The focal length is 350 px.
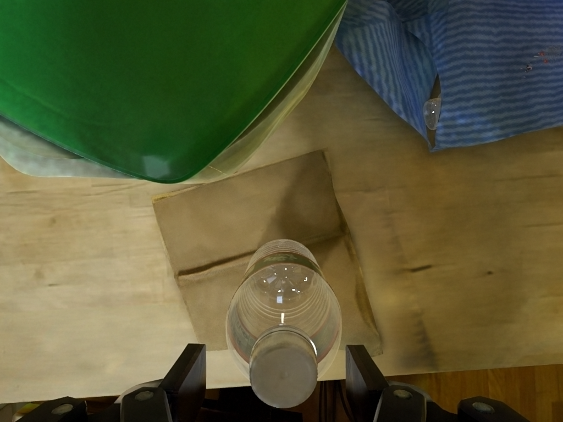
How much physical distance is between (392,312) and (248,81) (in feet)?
0.943

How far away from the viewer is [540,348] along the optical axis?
1.112ft

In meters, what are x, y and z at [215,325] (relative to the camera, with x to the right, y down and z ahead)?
(-0.064, 0.111, 0.336)

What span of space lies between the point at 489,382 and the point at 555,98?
4.311 ft

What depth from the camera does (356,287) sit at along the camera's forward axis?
1.099ft

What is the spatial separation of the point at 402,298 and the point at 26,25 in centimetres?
33.4

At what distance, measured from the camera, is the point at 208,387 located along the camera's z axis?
34.1cm

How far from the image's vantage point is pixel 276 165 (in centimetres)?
33.1

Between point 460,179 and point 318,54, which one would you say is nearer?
point 318,54

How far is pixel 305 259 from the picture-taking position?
0.227 m

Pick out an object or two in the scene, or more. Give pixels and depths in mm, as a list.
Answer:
- water bottle (301, 299): 165 mm

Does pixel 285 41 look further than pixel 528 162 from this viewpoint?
No

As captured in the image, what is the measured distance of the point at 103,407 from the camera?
1.690 ft

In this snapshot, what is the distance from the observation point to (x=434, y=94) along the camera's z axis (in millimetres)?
329

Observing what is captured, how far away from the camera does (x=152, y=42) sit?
111 mm

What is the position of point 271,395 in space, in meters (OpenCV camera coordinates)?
(-0.004, 0.072, 0.136)

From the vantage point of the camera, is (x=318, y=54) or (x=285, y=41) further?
(x=318, y=54)

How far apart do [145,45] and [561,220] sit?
0.388 m
